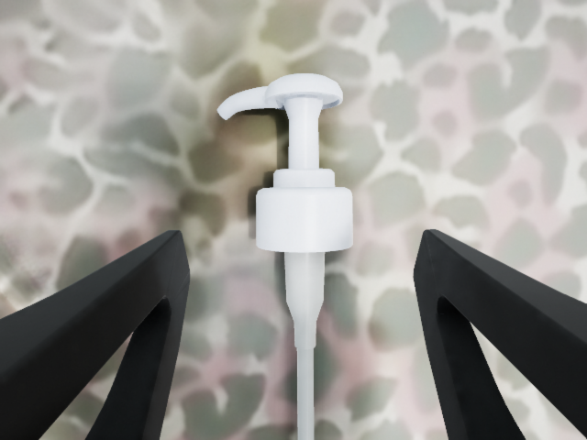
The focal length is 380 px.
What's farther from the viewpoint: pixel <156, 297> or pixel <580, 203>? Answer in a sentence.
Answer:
Pixel <580, 203> is the more distant one.
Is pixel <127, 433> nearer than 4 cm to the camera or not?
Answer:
No.
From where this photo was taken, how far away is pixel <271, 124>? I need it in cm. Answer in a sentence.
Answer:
It's roughly 13.8 cm from the lens.
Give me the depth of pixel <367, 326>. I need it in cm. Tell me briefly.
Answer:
Estimated at 13.7 cm.
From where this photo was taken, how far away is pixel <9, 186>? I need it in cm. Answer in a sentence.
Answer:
I'd estimate 13.8 cm.
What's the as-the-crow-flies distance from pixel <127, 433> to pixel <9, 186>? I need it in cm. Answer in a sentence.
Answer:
My estimate is 11.7 cm.
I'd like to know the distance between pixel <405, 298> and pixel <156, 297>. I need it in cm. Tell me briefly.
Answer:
Best guess: 9.6 cm.
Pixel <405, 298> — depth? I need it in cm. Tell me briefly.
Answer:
Estimated at 13.7 cm.
